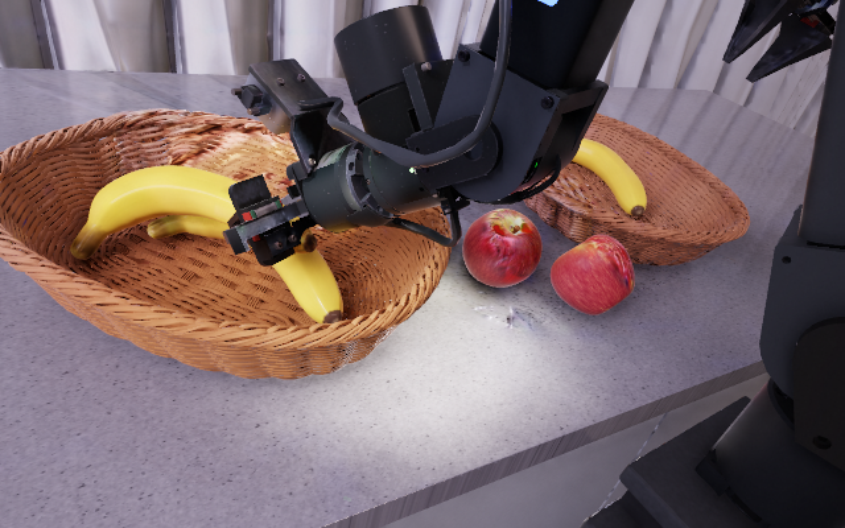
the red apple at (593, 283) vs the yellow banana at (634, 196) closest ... The red apple.
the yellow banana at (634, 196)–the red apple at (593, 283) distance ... 0.258 m.
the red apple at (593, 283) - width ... 0.074 m.
